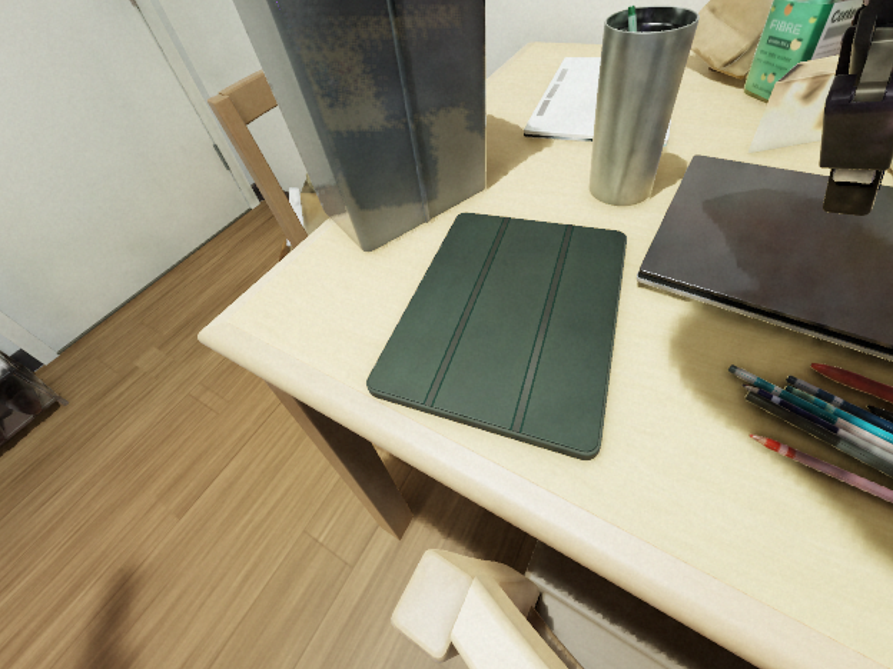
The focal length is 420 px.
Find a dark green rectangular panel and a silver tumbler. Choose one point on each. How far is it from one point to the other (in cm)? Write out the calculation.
Dark green rectangular panel: pixel (524, 323), depth ≈ 38.3 cm
Silver tumbler: pixel (628, 119), depth ≈ 42.4 cm
Difference across the image ≈ 23.0 cm
Depth difference = 42.4 - 38.3 = 4.1 cm
Straight-line distance = sqrt(difference across the image^2 + depth difference^2) = sqrt(23.0^2 + 4.1^2) = 23.4 cm
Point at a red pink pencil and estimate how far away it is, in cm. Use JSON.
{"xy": [837, 473], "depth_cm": 27.3}
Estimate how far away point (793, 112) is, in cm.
50.6
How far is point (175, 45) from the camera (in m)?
1.58
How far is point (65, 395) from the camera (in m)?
1.39
